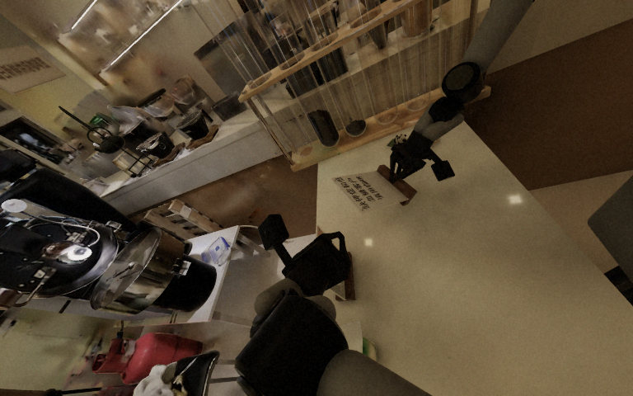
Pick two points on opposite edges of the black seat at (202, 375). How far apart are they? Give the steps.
Physical span ≈ 18.5 cm
Endpoints: (198, 354), (207, 392)
Apparent span = √((207 - 198)² + (392 - 354)²) = 39 px
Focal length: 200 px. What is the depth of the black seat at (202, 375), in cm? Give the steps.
Distance from the camera = focal length · physical span / apparent span = 200 · 18.5 / 39 = 94.9 cm
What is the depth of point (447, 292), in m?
0.450
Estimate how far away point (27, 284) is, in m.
0.899
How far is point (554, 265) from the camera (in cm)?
40.1
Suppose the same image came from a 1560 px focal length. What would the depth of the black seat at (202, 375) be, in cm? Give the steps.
Distance from the camera = focal length · physical span / apparent span = 1560 · 18.5 / 39 = 740.0 cm
